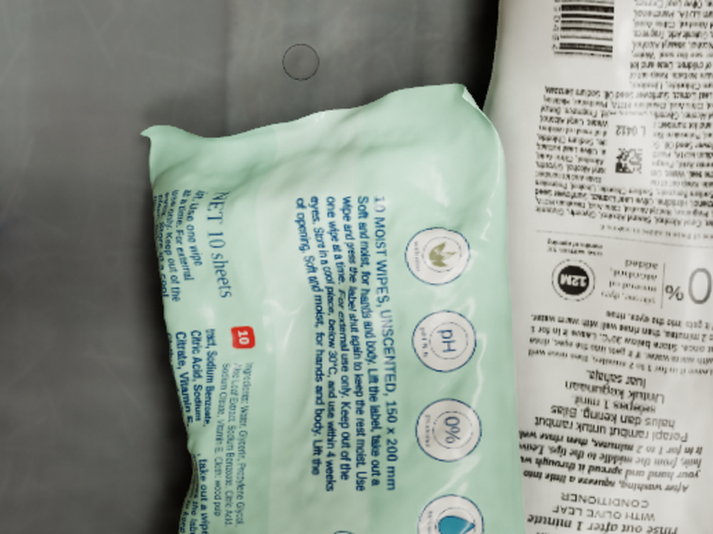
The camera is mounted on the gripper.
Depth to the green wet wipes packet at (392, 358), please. The z-distance from the camera to the green wet wipes packet at (392, 358) is 28.1 centimeters.
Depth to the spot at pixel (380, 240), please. The z-distance from the camera to the spot at pixel (380, 240) is 27.7 centimeters.
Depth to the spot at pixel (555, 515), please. The z-distance from the camera to the spot at pixel (555, 515) is 29.3 centimeters.
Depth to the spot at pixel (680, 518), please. The z-distance from the camera to the spot at pixel (680, 518) is 29.0 centimeters.
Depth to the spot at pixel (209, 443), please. The z-distance from the camera to the spot at pixel (209, 443) is 28.7 centimeters.
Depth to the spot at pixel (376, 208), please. The z-distance from the camera to the spot at pixel (376, 208) is 27.7 centimeters.
